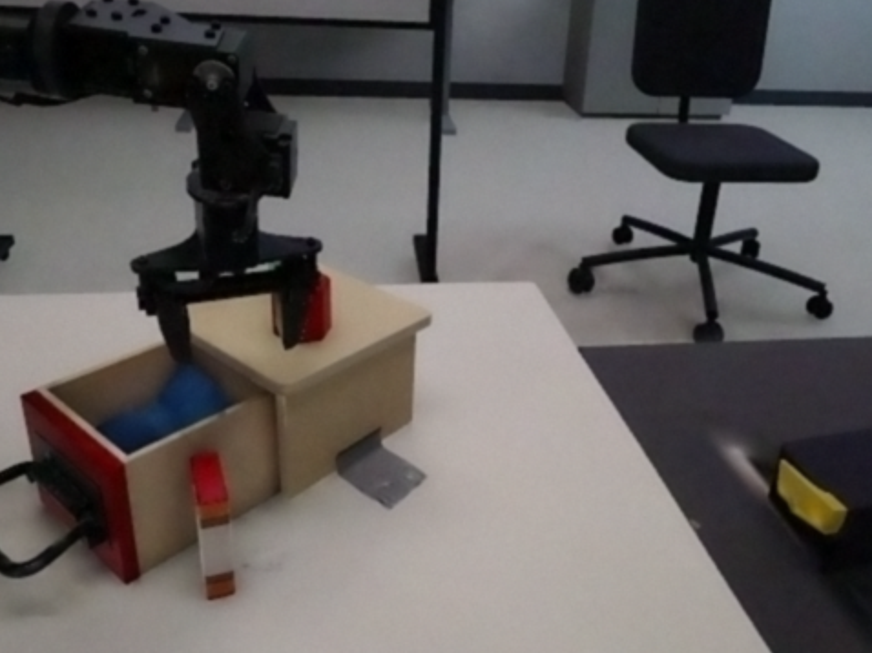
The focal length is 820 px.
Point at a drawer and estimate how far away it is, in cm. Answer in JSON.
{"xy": [128, 502], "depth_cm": 49.3}
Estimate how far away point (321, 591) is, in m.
0.516
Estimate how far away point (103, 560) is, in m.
0.525
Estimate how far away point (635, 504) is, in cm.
60.9
